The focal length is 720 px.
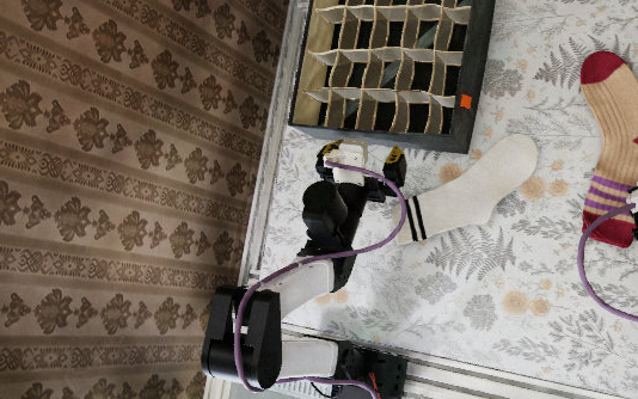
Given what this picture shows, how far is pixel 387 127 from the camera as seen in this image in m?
1.353

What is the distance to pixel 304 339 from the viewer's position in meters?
1.099

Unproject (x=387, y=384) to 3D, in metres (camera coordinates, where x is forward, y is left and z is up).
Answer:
(1.245, -0.120, -0.321)

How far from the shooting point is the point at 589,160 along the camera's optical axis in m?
1.180

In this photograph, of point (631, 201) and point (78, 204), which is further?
point (78, 204)

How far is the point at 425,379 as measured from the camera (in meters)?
1.253

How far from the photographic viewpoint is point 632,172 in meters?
1.137

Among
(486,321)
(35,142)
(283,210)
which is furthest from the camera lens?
(283,210)

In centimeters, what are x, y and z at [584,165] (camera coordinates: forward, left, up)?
(118.2, -43.8, 5.6)

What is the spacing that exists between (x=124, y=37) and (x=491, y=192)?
0.660 m

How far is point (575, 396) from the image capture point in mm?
1141

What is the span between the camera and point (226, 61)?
139.7cm

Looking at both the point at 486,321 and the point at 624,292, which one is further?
the point at 486,321

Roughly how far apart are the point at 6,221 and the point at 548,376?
2.816ft

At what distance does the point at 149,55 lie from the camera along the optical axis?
1208mm

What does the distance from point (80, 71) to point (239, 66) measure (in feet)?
1.358

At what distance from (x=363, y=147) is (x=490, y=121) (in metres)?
0.259
